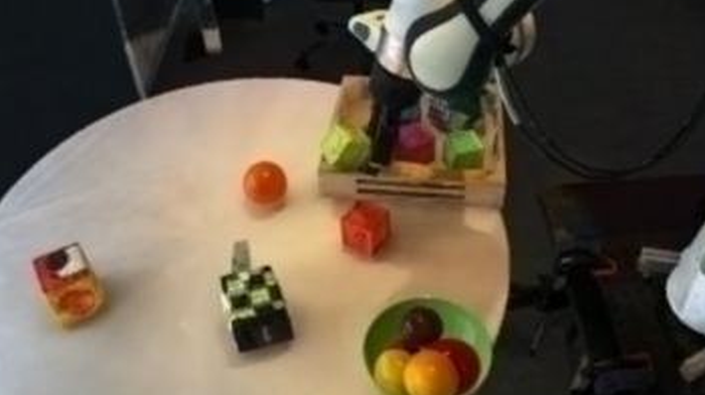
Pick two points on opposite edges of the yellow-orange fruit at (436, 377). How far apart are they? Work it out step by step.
True size ≈ 5.9 cm
Opposite edges: (404, 377), (459, 377)
Size in pixels = 459 - 404 = 55 px
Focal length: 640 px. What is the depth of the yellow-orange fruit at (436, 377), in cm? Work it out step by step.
Depth = focal length · true size / size in pixels = 640 · 5.9 / 55 = 68.7 cm
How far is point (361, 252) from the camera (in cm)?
95.7
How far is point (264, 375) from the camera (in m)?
0.81
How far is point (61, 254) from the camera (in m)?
0.86
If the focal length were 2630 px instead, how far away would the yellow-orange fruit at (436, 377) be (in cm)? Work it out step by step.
Depth = focal length · true size / size in pixels = 2630 · 5.9 / 55 = 282.1 cm
